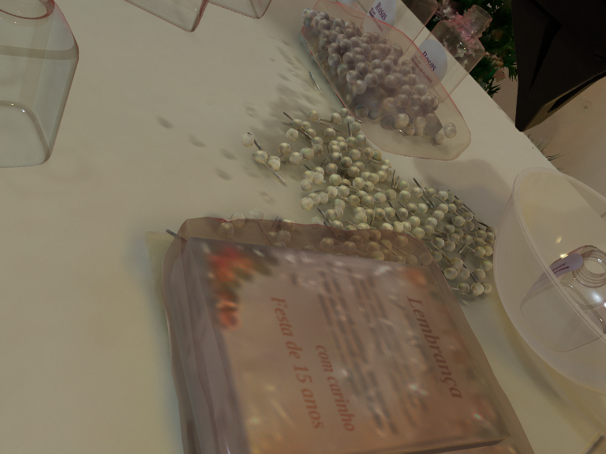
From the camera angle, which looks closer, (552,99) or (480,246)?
(552,99)

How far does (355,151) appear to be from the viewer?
0.827ft

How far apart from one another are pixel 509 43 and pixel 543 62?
0.635 m

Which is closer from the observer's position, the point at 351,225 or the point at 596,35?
the point at 596,35

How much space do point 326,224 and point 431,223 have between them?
0.199ft

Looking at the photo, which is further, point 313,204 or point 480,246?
point 480,246

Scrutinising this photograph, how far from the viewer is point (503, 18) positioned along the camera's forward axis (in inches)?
30.53

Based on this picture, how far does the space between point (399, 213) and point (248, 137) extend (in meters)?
0.076

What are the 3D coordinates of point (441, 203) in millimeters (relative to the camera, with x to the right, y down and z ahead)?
(67, -11, 265)

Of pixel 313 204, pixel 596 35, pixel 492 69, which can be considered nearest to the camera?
pixel 596 35

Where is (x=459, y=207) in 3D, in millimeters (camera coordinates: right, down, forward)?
(78, -10, 273)

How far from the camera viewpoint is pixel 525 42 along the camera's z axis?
8.35 inches

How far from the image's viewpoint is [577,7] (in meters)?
0.184

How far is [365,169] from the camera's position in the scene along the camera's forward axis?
9.85 inches

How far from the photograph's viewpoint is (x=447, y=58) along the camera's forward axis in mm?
324

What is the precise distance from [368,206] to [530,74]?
0.085 meters

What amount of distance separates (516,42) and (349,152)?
0.271 feet

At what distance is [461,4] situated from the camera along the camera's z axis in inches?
29.68

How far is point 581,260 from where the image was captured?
0.776 feet

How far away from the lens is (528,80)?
0.745ft

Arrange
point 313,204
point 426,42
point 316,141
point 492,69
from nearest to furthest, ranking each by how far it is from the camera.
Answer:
point 313,204 < point 316,141 < point 426,42 < point 492,69

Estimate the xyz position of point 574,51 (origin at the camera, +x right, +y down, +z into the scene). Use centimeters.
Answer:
(9.4, -6.1, 18.9)

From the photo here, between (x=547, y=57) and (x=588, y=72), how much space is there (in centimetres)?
2.0
